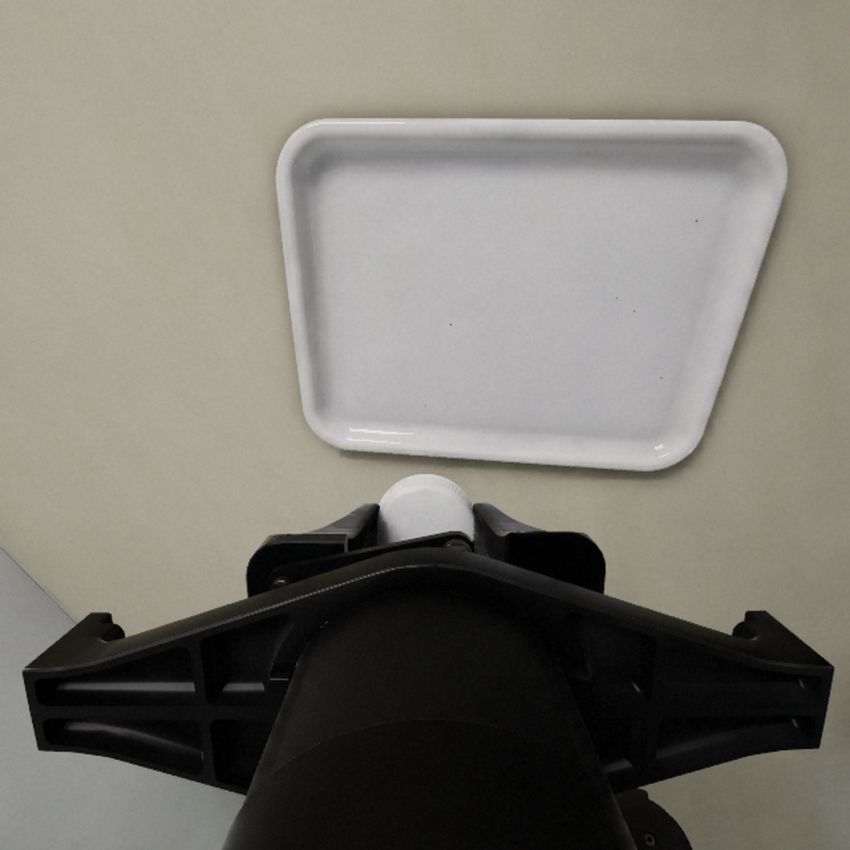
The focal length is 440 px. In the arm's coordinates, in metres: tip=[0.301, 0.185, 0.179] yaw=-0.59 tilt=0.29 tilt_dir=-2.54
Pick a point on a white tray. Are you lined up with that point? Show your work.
White tray: at (623, 307)
Going straight down, the gripper lands at: (447, 398)
Offset right in the picture ≈ 0.102 m
Offset up in the picture ≈ 0.063 m
Picture right, in the arm's axes = (cos(yaw), sin(yaw)) = (cos(-0.59), sin(-0.59)) = (0.831, -0.556)
Picture up, in the arm's axes = (-sin(yaw), cos(yaw)) = (0.556, 0.831)
Move = offset right · picture right + offset up · picture up = 0.102 · (0.831, -0.556) + 0.063 · (0.556, 0.831) = (0.120, -0.004) m
New position = tip + move = (0.301, 0.185) + (0.120, -0.004) = (0.421, 0.181) m
Length of the move = √(0.120² + (-0.004)²) = 0.120 m
Lined up (within 0.02 m)? 0.120 ≥ 0.02, so no
